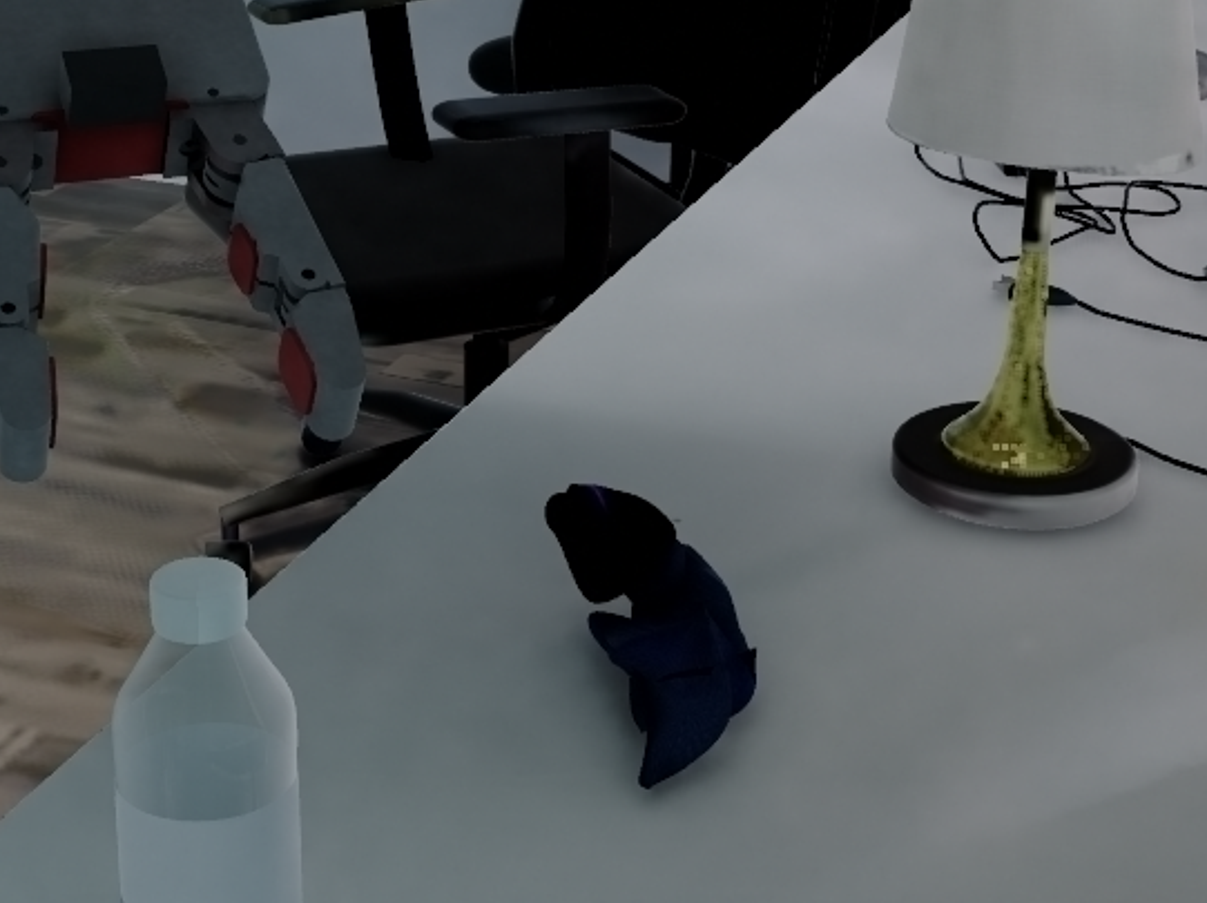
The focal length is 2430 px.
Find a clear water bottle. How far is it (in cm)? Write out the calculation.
Location: (233, 843)
Edges: (113, 770), (298, 763)
Span in pixels = √((298 − 113)² + (770 − 763)²) = 185 px
Physical span ≈ 6.0 cm
Depth = focal length × physical span / span in pixels = 2430 × 6.0 / 185 = 78.8 cm
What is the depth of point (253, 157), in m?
1.02
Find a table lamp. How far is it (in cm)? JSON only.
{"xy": [1018, 5], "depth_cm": 121.1}
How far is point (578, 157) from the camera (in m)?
2.51
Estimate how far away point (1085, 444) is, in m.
1.35
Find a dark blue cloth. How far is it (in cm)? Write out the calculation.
Location: (630, 556)
Edges: (596, 641), (729, 594)
Span in pixels = √((729 − 596)² + (641 − 594)²) = 141 px
Physical span ≈ 6.7 cm
Depth = focal length × physical span / span in pixels = 2430 × 6.7 / 141 = 115.5 cm
